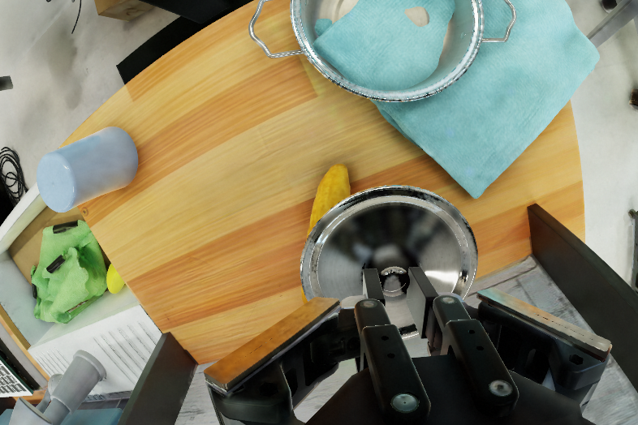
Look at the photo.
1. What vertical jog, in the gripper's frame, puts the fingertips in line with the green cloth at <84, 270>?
It's 4.9 cm down in the gripper's frame.
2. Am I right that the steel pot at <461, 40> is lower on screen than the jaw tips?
No.
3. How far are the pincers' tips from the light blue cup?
I'd put it at 19.0 cm.
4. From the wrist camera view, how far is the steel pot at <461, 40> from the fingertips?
The gap is 14.4 cm.
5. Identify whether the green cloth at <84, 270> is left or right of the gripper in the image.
The answer is left.
